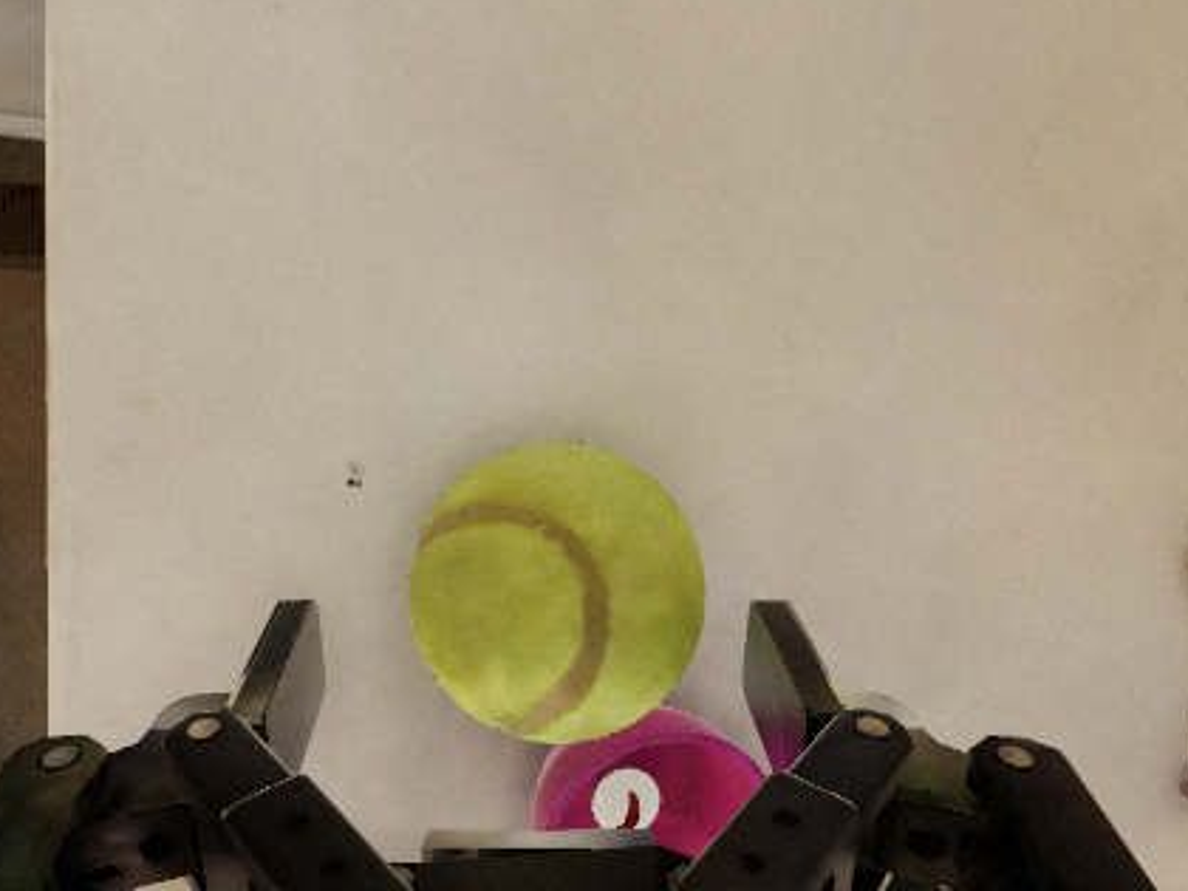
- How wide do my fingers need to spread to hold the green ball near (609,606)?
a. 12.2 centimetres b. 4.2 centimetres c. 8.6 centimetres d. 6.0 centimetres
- d.
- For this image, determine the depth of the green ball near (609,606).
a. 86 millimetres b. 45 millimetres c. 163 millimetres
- c.
